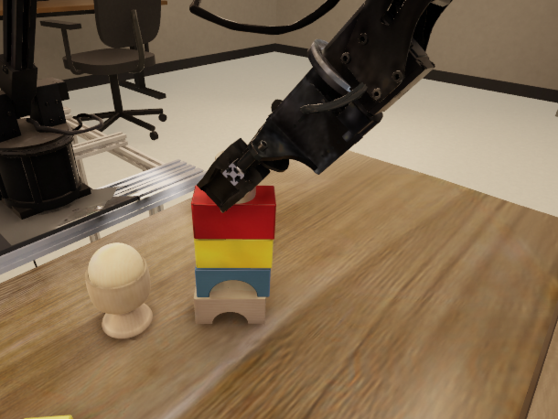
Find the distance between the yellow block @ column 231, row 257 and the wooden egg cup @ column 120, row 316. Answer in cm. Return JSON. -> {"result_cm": 10.9}
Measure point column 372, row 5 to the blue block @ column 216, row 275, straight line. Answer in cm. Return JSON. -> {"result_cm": 21.5}
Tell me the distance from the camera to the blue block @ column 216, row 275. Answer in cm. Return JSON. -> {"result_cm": 32.0}
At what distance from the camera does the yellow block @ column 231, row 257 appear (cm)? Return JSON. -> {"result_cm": 31.3}
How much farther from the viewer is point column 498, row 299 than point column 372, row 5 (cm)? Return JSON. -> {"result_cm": 19.9}
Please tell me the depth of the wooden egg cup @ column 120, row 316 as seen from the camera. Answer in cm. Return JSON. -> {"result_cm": 32.7}
